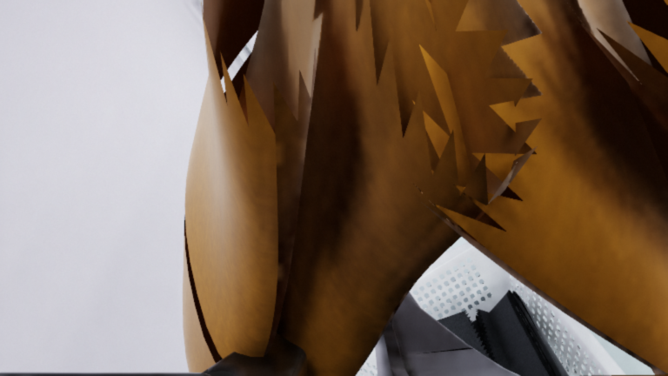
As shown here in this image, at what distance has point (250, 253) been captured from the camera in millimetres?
62

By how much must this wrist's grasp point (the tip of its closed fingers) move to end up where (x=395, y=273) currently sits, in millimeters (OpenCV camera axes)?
(1, -11, -87)

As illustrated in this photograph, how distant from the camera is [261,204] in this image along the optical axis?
4.8cm

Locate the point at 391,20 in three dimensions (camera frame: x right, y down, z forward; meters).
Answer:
(0.007, -0.020, 0.063)

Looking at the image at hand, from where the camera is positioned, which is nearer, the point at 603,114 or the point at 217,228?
the point at 603,114

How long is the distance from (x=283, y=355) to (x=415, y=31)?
2.14 inches

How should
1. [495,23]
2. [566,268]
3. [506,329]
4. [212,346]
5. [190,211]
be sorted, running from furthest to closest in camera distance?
[506,329] > [212,346] > [190,211] > [495,23] > [566,268]

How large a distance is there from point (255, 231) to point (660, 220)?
0.040 m

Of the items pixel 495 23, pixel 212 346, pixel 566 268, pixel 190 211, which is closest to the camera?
pixel 566 268

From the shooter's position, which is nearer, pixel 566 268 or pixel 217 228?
pixel 566 268

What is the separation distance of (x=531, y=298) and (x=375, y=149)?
26.09 inches

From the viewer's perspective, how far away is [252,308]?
0.073 m

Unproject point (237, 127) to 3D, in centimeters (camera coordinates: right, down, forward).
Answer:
(-0.7, -0.5, 3.9)

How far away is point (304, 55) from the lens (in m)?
0.050

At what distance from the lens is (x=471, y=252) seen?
2.271 ft

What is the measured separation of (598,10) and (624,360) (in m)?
0.700

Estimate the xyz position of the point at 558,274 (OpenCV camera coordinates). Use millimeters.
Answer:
(16, 6, 38)

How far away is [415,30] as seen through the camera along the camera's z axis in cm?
5.6

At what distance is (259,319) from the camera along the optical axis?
74 millimetres

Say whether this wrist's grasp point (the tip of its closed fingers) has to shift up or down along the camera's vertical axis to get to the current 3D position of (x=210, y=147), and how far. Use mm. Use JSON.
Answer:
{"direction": "up", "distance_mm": 26}

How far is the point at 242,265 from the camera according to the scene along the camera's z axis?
67mm

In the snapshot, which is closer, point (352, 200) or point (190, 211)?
point (352, 200)

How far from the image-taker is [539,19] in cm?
4.4

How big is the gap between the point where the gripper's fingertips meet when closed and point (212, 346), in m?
0.057

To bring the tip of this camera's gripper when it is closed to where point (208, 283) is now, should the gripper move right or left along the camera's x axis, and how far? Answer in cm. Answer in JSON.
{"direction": "left", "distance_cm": 2.7}
